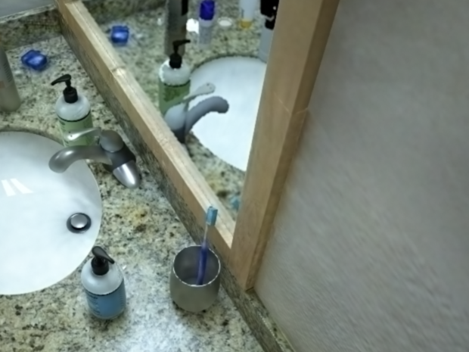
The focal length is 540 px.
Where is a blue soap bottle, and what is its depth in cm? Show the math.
Position in the image: (105, 289)
Endpoints: (84, 290), (124, 285)
Span in pixels = √((124 - 84)² + (290 - 285)²) = 40 px
True span ≈ 6.6 cm
Distance = focal length × true span / span in pixels = 540 × 6.6 / 40 = 89.1 cm
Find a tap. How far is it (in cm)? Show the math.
Position in the image: (126, 169)
Endpoints: (59, 150), (136, 167)
Span in pixels = √((136 - 59)² + (167 - 150)²) = 79 px
True span ≈ 16.2 cm
Distance = focal length × true span / span in pixels = 540 × 16.2 / 79 = 110.7 cm
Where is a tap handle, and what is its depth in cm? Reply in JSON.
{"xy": [108, 140], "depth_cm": 106.4}
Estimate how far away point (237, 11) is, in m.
0.617
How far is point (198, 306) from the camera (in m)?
0.927
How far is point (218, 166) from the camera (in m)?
0.836
